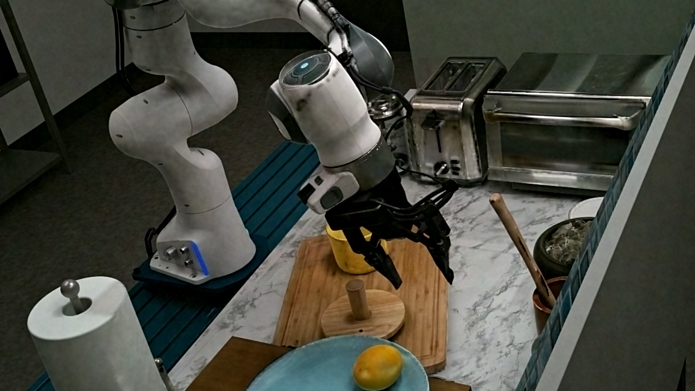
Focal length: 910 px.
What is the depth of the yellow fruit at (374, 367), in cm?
122.6
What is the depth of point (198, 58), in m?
1.641
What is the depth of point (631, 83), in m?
1.699
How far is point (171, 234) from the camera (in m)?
1.811
